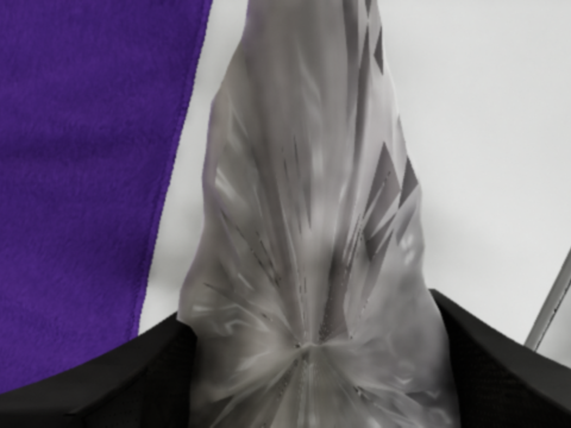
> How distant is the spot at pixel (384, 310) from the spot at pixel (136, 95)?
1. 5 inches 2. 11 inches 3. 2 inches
1. 5 inches
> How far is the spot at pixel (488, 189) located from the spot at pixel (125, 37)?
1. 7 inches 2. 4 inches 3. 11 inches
1. 7 inches
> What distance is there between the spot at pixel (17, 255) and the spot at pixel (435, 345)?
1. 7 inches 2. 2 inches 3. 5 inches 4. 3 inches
1. 7 inches
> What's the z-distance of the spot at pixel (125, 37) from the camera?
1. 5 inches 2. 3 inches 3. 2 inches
1. 5 inches
